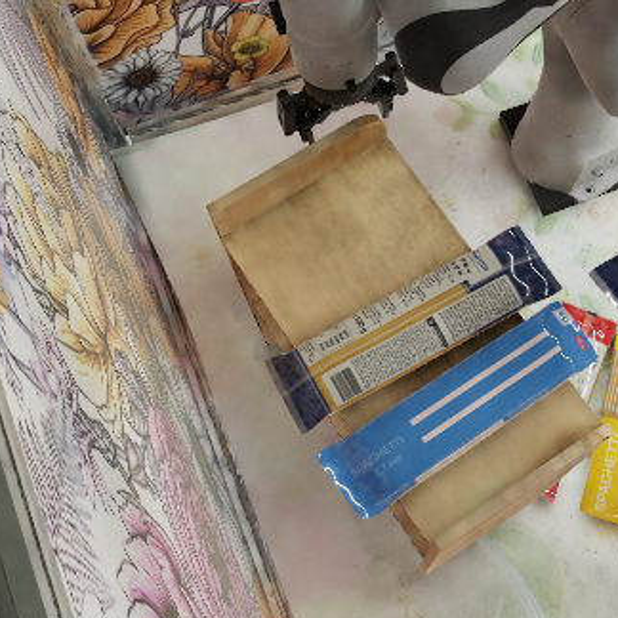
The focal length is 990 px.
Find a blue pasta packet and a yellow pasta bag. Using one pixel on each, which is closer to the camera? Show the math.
Blue pasta packet: pixel (502, 380), depth ≈ 92.6 cm
Yellow pasta bag: pixel (617, 468), depth ≈ 135.6 cm
Compare the depths: 92.6 < 135.6
Answer: blue pasta packet
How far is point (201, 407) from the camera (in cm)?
140.1
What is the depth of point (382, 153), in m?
1.02
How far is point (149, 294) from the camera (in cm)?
135.9
